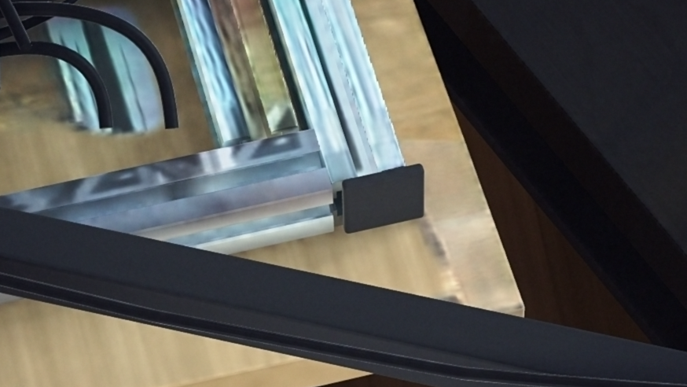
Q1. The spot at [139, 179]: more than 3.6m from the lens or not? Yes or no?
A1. no

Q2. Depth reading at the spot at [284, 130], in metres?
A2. It's 1.77m away.

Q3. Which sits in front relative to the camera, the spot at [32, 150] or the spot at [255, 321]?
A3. Going with the spot at [255, 321].

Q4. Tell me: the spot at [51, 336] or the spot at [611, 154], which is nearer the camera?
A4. The spot at [51, 336] is closer.

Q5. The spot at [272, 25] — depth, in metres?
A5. 1.83m, roughly.

